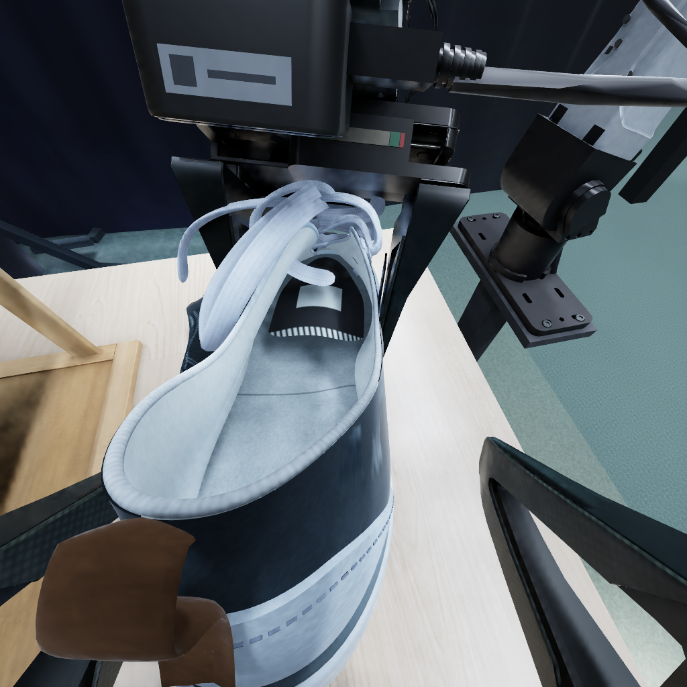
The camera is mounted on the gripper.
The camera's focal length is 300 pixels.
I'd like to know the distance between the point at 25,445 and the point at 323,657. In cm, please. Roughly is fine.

Looks like 35 cm.

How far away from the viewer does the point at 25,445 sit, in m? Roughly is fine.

0.27 m.

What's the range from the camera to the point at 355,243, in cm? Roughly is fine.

Its depth is about 14 cm.

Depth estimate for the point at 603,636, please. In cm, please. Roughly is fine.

The depth is 7 cm.

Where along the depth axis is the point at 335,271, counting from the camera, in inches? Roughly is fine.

It's about 6 in away.

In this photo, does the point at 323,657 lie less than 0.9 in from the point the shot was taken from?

No.

